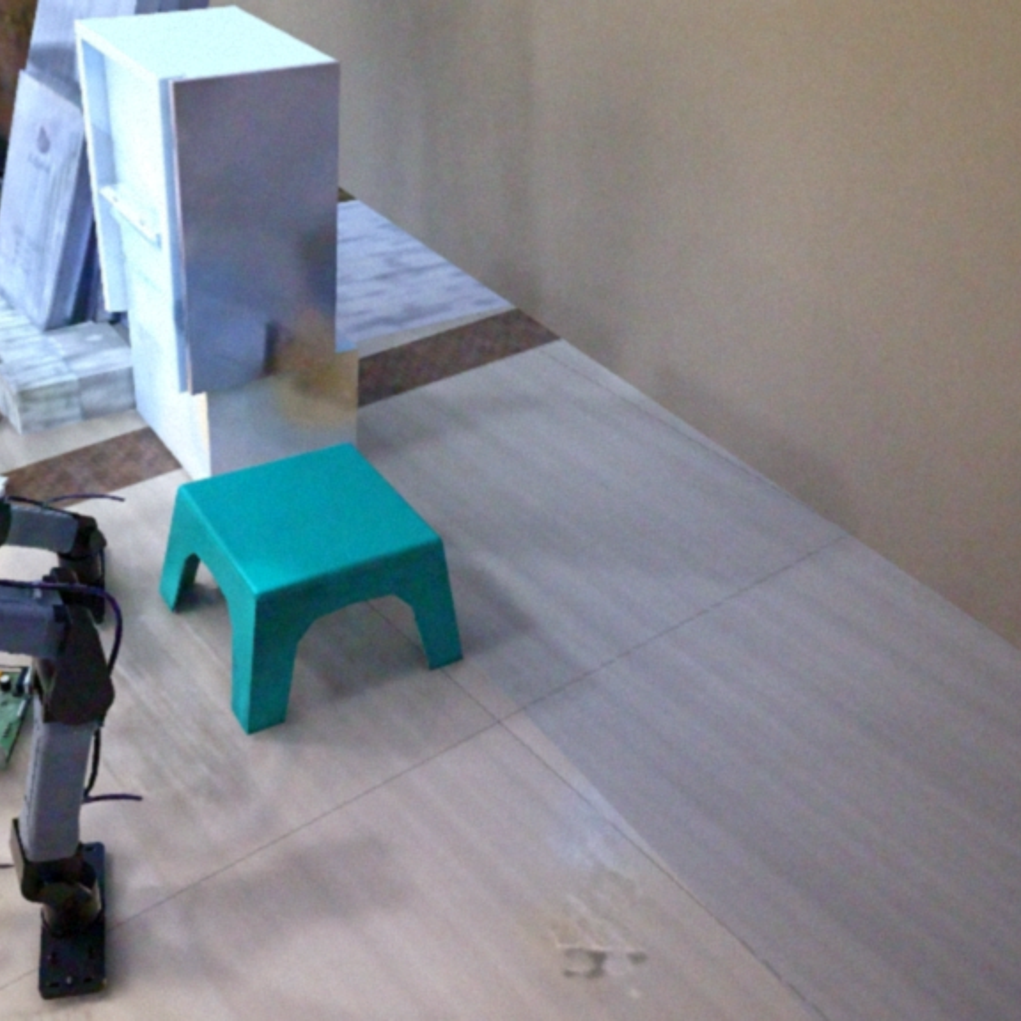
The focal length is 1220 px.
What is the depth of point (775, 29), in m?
1.951
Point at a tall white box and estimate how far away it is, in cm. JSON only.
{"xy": [206, 85], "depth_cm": 168.0}
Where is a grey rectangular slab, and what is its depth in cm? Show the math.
Location: (54, 250)
Edges: (29, 320), (64, 87)
Span in pixels = √((64 − 29)² + (320 − 87)²) = 236 px
Physical span ≈ 44.9 cm
Depth = focal length × physical span ÷ span in pixels = 1220 × 44.9 ÷ 236 = 232.1 cm
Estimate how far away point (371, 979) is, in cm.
136.2
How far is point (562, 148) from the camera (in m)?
2.484
